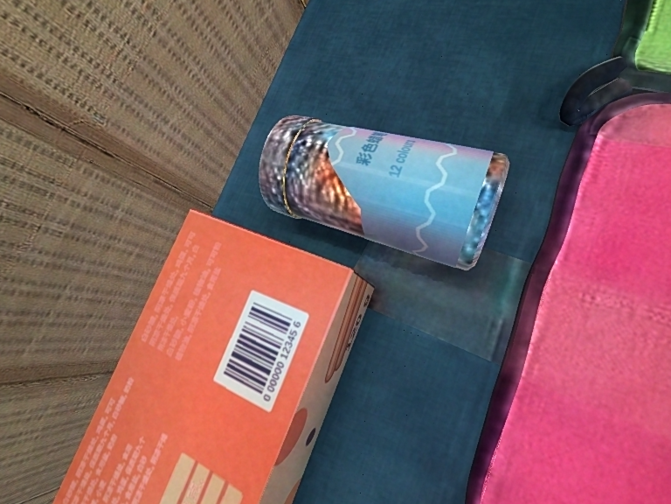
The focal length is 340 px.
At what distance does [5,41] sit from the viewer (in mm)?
449

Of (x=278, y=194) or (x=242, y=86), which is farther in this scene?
(x=242, y=86)

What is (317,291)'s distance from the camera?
0.461ft

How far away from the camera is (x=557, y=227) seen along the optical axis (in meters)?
0.164

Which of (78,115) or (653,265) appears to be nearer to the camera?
(653,265)

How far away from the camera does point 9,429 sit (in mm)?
734

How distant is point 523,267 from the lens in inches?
6.62

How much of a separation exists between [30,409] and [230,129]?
2.519 ft

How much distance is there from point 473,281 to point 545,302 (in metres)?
0.033

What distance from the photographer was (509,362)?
156mm

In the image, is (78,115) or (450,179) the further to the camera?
(78,115)

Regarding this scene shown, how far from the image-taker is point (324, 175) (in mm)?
153

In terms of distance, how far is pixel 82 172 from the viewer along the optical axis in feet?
2.006

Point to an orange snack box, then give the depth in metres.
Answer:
(232, 386), 0.140 metres

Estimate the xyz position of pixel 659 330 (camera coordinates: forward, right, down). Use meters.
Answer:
(0.144, 0.137, 0.033)

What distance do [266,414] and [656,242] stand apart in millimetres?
185

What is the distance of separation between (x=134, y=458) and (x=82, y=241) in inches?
26.66

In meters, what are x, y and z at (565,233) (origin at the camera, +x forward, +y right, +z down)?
(0.163, 0.110, -0.009)
